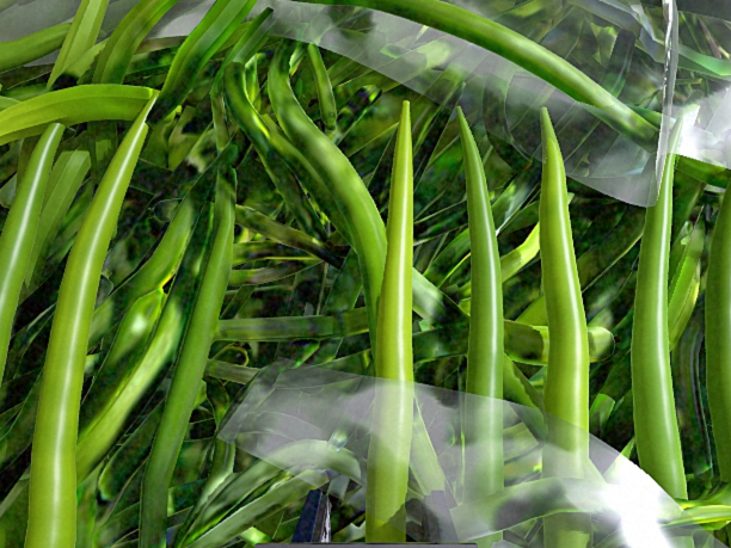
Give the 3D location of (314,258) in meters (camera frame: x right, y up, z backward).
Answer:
(-0.019, 0.006, -0.234)

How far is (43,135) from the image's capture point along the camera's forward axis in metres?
0.22

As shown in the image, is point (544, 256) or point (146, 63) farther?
point (146, 63)

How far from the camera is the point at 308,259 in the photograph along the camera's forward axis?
236 mm

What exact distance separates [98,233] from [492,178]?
167mm

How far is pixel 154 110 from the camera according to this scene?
0.724ft

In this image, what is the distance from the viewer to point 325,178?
0.21m

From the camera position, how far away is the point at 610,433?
214 millimetres

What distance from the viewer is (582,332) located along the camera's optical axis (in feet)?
0.63

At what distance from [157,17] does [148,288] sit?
95mm

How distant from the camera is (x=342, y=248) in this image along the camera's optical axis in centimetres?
23.1

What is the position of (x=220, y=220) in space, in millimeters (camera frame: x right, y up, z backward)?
(-50, 18, -218)

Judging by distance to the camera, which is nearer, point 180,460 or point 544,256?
point 544,256

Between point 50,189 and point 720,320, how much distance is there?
233mm

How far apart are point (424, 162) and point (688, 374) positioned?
12.5cm

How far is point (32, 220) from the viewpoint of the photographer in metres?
0.21
